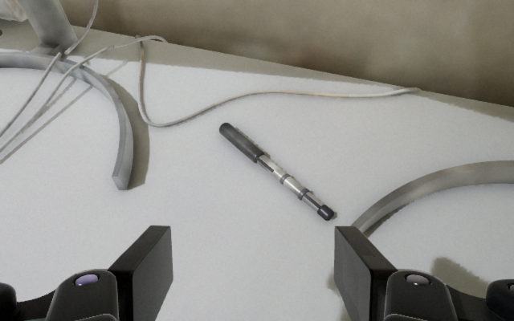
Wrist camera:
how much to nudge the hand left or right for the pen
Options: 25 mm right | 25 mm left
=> 25 mm right
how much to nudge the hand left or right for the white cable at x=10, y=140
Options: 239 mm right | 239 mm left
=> 239 mm left
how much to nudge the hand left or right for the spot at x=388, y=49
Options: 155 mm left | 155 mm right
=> 155 mm right
